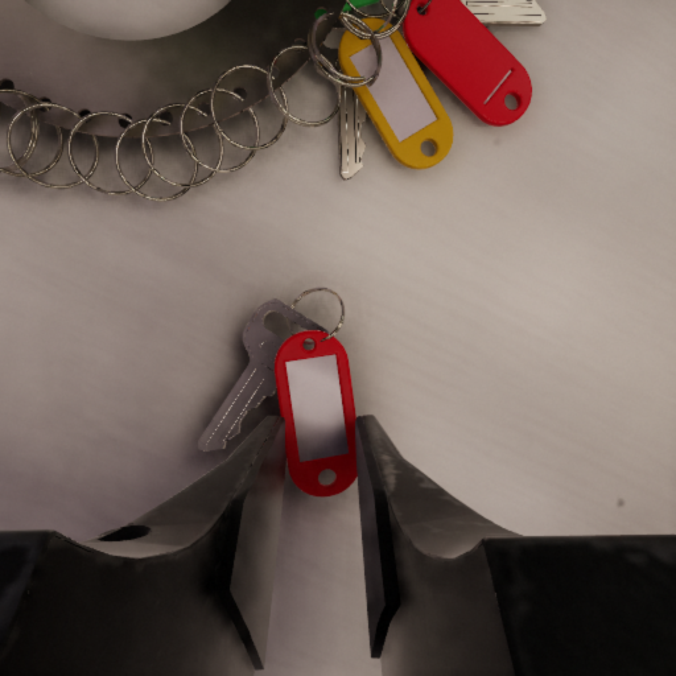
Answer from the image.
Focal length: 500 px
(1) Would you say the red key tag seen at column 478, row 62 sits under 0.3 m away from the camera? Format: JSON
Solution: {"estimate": true}
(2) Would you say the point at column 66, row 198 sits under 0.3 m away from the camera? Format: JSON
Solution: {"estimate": true}
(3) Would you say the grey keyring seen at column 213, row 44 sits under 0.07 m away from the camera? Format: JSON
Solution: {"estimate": false}
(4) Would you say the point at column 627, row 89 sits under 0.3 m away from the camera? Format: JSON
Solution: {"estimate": true}
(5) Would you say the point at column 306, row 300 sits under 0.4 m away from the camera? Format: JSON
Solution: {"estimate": true}
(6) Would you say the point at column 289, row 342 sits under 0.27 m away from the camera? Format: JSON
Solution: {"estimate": true}
